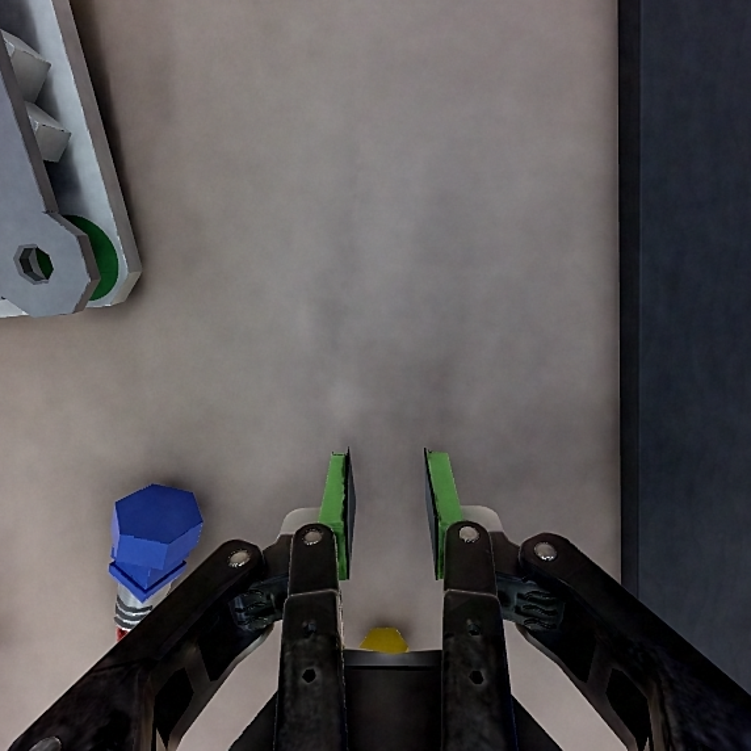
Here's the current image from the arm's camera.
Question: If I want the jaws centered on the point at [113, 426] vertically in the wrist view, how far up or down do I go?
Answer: To line the gripper up with the point at [113, 426] in its own frame, it must move 0.5 centimetres up.

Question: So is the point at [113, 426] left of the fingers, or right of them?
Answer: To reach the point at [113, 426], the hand has to go left.

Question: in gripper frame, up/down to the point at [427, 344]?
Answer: In the wrist camera image, the vertical offset of the point at [427, 344] from the gripper's pointing line is 4.3 centimetres up.

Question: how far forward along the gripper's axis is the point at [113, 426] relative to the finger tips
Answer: Depth-wise, along the approach, the point at [113, 426] lies in front of the fingers by 2.3 centimetres.

